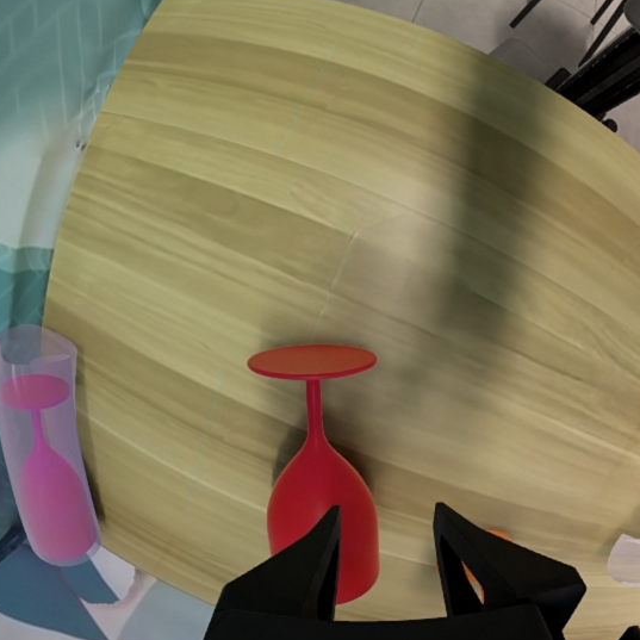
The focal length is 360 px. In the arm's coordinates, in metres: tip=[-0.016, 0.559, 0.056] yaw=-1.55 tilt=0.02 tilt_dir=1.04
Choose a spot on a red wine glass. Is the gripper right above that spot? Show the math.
Red wine glass: pixel (297, 490)
Spot straight below the gripper: (379, 407)
Error right in the picture ≈ -0.051 m
Error up in the picture ≈ -0.031 m
Picture right, in the arm's axes = (cos(yaw), sin(yaw)) = (cos(-1.55), sin(-1.55)) = (0.021, -1.000)
Picture up, in the arm's axes = (-sin(yaw), cos(yaw)) = (1.000, 0.021)
Move = error right * picture right + error up * picture up = -0.051 * (0.021, -1.000) + (-0.031) * (1.000, 0.021) = (-0.032, 0.050) m
New position = tip + move = (-0.016, 0.559) + (-0.032, 0.050) = (-0.048, 0.609) m
Length of the move = sqrt((-0.032)^2 + 0.050^2) = 0.059 m
Lined up (within 0.02 m)? 0.059 >= 0.02, so no
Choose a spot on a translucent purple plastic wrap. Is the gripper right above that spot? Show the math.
Translucent purple plastic wrap: pixel (36, 463)
Spot straight below the gripper: (379, 407)
Error right in the picture ≈ -0.273 m
Error up in the picture ≈ -0.039 m
Picture right, in the arm's axes = (cos(yaw), sin(yaw)) = (cos(-1.55), sin(-1.55)) = (0.021, -1.000)
Picture up, in the arm's axes = (-sin(yaw), cos(yaw)) = (1.000, 0.021)
Move = error right * picture right + error up * picture up = -0.273 * (0.021, -1.000) + (-0.039) * (1.000, 0.021) = (-0.045, 0.272) m
New position = tip + move = (-0.016, 0.559) + (-0.045, 0.272) = (-0.061, 0.831) m
Length of the move = sqrt((-0.045)^2 + 0.272^2) = 0.276 m
Lined up (within 0.02 m)? 0.276 >= 0.02, so no
